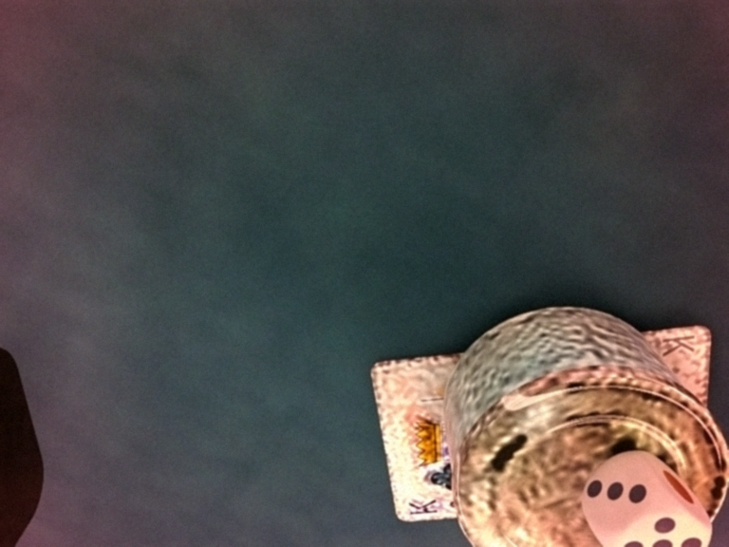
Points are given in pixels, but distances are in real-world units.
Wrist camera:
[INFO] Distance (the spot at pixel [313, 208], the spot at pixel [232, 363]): 4.9 centimeters
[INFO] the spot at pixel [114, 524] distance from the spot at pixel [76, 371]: 5.5 centimeters
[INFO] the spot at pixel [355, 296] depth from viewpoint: 15.9 centimeters
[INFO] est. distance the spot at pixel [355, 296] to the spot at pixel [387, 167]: 3.4 centimeters
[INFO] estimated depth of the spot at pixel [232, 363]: 16.7 centimeters
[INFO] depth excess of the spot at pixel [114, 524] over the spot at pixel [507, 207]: 4.2 centimeters
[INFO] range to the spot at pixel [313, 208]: 15.0 centimeters
